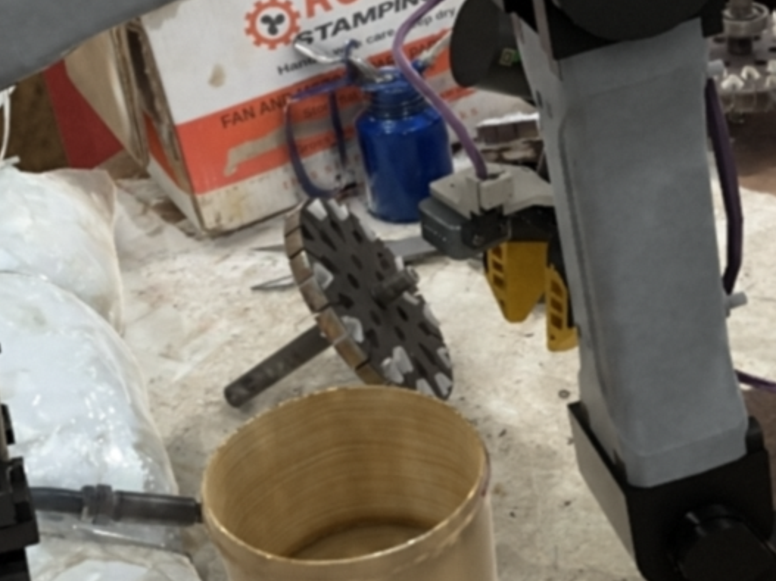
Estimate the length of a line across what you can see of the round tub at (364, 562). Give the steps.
Physical span ≈ 13.5 cm
Edge pixels: (221, 556), (492, 540)
Apparent span = √((492 - 221)² + (556 - 540)²) = 271 px
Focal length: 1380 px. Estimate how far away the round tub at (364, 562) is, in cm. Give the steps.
Depth = focal length × physical span / apparent span = 1380 × 13.5 / 271 = 68.7 cm
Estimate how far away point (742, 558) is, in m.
0.56
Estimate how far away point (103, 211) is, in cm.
110.8
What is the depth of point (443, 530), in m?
0.65
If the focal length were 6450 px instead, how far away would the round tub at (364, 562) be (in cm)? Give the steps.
Depth = focal length × physical span / apparent span = 6450 × 13.5 / 271 = 321.3 cm
